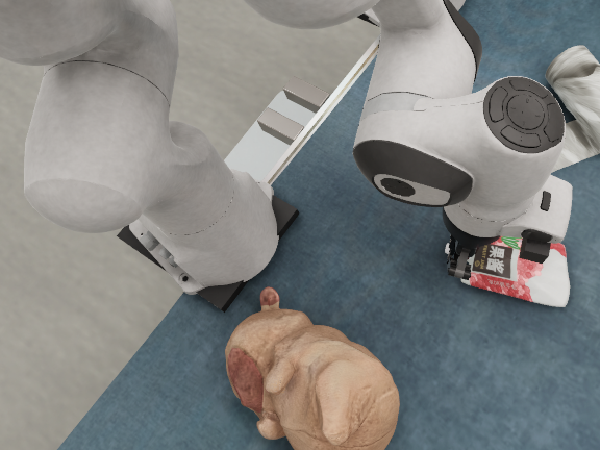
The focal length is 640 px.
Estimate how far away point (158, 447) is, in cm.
79.5
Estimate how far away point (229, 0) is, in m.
2.10
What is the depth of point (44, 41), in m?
0.44
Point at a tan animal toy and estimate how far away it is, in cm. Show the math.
Location: (301, 403)
Opposite edges: (230, 338), (389, 440)
Apparent span = √((389 - 230)² + (440 - 338)²) = 189 px
True span ≈ 21.7 cm
Depth = focal length × true span / apparent span = 640 × 21.7 / 189 = 73.5 cm
